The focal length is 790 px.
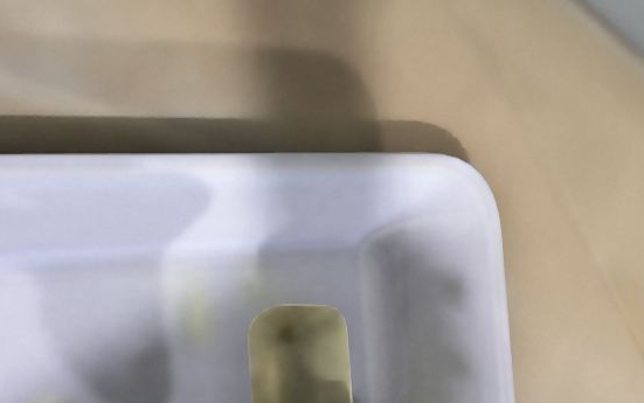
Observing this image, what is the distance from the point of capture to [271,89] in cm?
23.5

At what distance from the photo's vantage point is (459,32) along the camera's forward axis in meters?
0.267

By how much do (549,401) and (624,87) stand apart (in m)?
0.122

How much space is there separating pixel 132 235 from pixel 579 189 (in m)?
0.164

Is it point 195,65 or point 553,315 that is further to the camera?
point 553,315

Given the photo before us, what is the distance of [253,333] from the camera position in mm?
174

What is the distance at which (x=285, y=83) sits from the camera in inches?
9.33

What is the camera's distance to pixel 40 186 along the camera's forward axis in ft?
0.590

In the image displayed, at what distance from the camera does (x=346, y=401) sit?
17.2 centimetres

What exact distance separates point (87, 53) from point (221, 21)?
4.0 centimetres

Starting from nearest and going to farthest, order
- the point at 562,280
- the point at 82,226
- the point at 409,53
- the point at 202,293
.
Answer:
1. the point at 82,226
2. the point at 202,293
3. the point at 409,53
4. the point at 562,280

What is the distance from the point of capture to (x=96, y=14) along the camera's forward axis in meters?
0.214

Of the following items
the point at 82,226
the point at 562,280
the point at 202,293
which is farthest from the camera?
the point at 562,280

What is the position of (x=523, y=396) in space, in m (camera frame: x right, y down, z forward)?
(0.068, 0.066, 0.266)

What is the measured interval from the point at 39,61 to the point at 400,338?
0.130m

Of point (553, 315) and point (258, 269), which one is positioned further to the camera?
point (553, 315)

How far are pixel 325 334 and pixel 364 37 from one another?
11.6cm

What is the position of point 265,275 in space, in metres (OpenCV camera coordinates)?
(-0.016, 0.021, 0.226)

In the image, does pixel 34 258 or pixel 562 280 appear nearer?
pixel 34 258

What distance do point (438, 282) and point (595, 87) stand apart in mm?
111

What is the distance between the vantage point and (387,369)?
24.0cm

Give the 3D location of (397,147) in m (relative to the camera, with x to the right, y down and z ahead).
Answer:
(0.024, -0.017, 0.252)

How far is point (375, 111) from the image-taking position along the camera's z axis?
250 mm
